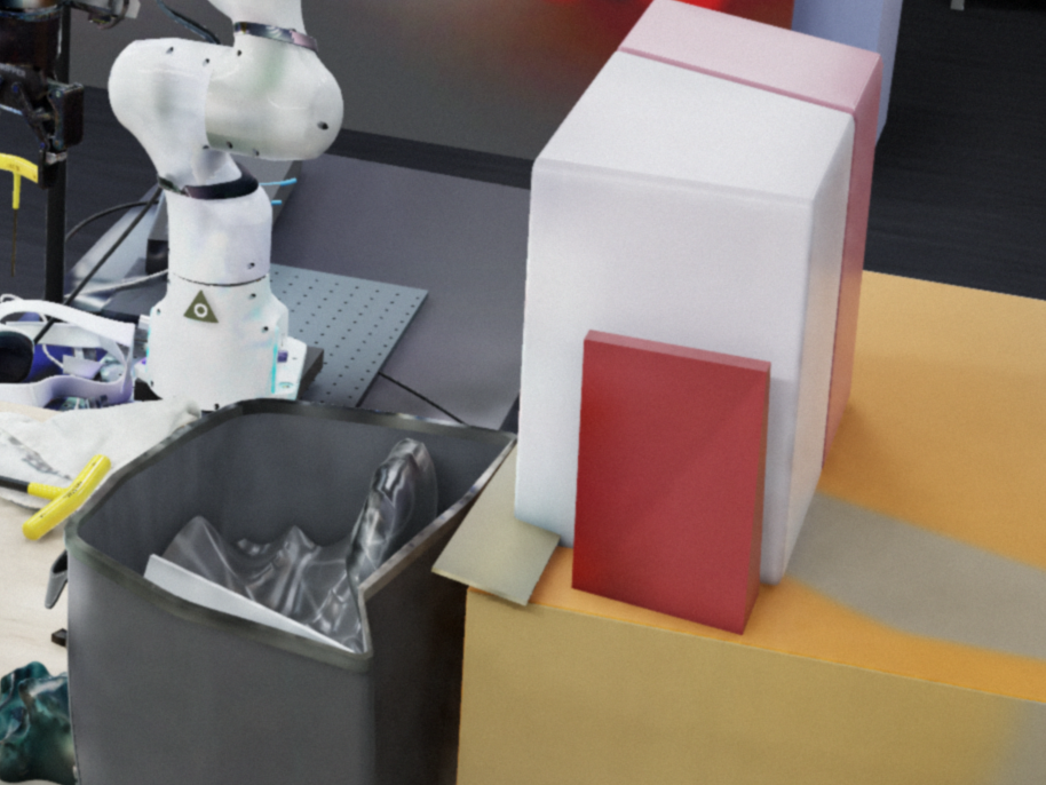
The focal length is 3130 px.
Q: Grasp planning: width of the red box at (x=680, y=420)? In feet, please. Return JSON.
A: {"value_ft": 0.4}
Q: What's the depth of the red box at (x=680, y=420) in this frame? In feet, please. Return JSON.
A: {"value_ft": 7.1}
